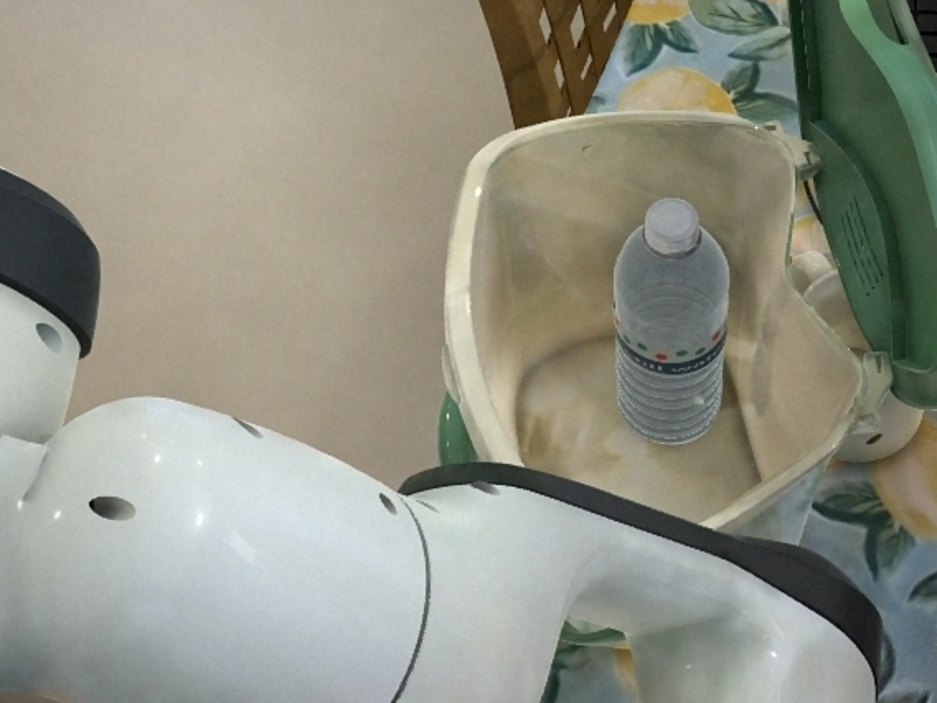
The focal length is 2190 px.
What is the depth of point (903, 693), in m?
1.255
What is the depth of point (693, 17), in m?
1.520
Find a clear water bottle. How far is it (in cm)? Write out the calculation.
Location: (668, 385)
Opposite edges: (615, 334), (727, 334)
Span in the image = 727 - 615 = 112 px
Actual span ≈ 6.3 cm
Depth = focal length · actual span / span in the image = 2190 · 6.3 / 112 = 123.2 cm
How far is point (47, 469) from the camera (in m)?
0.658
